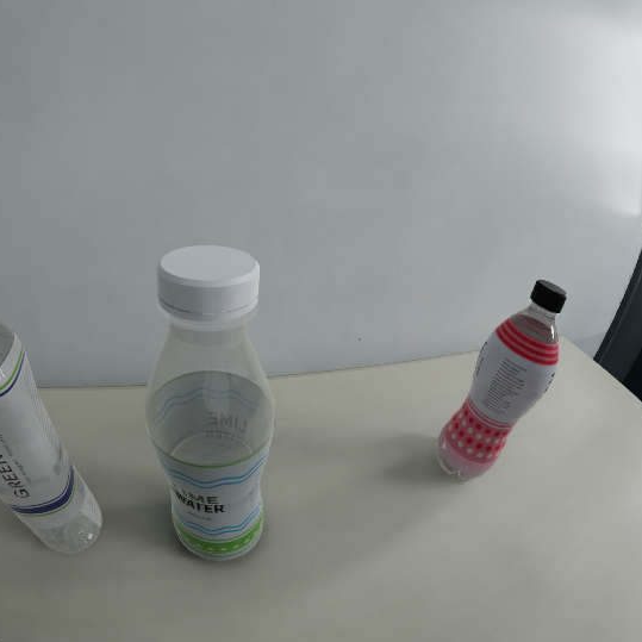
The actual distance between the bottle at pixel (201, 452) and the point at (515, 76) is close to 20.5 in.
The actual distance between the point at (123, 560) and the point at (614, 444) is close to 25.4 in.
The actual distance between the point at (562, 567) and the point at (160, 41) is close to 23.9 in.
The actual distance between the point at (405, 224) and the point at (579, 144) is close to 15.9 in.
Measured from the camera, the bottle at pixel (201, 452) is 5.3 in away.
